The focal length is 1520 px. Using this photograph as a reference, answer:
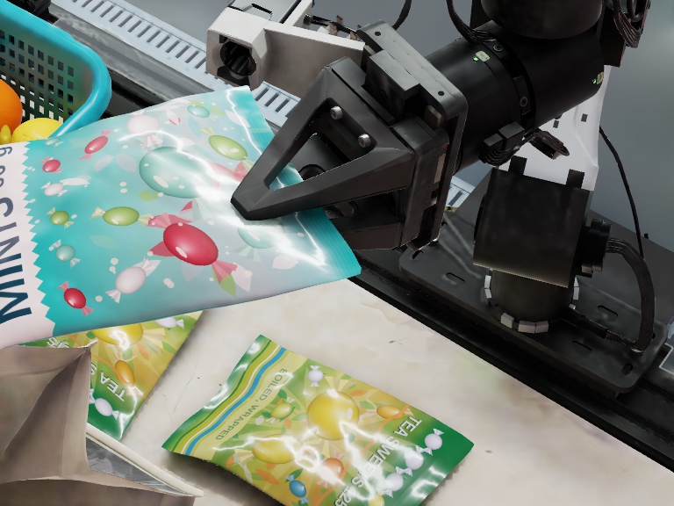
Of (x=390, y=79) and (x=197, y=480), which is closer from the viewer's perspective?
(x=390, y=79)

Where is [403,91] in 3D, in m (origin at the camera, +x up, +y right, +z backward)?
(0.071, 0.029, -0.671)

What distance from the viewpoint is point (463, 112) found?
2.216 ft

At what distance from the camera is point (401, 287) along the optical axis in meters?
1.182

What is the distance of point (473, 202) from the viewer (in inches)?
46.73

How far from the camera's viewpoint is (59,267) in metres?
0.651

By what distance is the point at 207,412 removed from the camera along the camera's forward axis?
3.602 feet

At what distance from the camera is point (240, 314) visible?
1.157 metres

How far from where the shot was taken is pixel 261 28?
2.415 feet

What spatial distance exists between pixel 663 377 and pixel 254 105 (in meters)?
0.512

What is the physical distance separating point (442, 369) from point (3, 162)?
1.620 feet

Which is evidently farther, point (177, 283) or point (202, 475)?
point (202, 475)

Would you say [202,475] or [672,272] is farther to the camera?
[672,272]

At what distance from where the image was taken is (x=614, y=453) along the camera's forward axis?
3.541ft

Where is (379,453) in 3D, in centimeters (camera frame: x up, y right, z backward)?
(-14.1, 3.0, -106.7)

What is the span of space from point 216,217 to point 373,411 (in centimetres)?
44.4

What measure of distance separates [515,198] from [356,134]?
1.105ft
